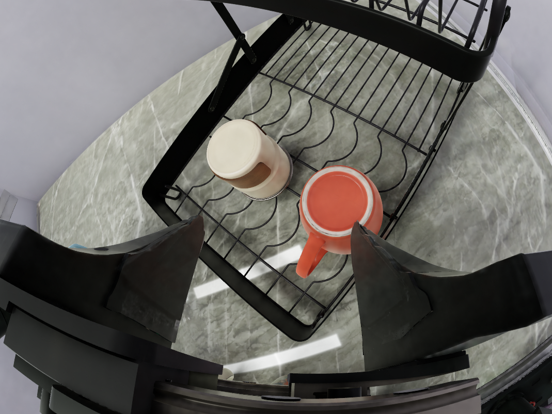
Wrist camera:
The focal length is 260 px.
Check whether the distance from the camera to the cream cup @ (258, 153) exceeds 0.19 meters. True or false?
True.
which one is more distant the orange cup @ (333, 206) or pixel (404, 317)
Of the orange cup @ (333, 206) and pixel (404, 317), the one with the larger depth is the orange cup @ (333, 206).
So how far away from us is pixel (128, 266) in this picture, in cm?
Relative to the camera, pixel (128, 266) sits at a depth of 7.9 centimeters.
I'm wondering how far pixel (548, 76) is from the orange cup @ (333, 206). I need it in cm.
Measured in 3D, the distance from the orange cup @ (333, 206) to pixel (548, 76) is 43.2 centimeters.
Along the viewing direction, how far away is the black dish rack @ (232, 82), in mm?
The camera is separated from the black dish rack @ (232, 82) by 342 millimeters.
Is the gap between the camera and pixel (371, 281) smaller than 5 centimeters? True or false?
False.
